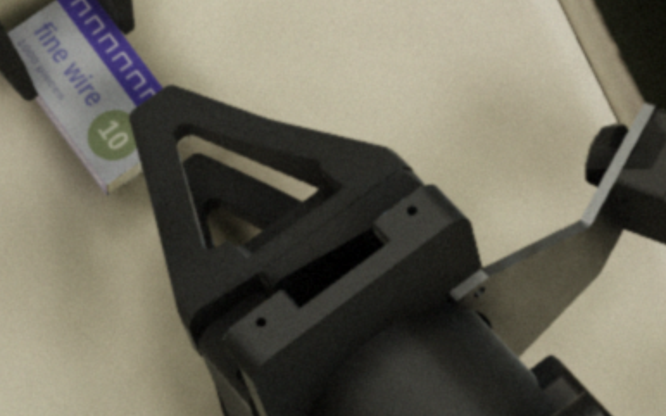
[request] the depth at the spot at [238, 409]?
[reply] 0.739 m.
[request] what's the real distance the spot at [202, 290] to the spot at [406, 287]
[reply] 0.050 m.
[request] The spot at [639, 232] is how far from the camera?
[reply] 0.755 m.
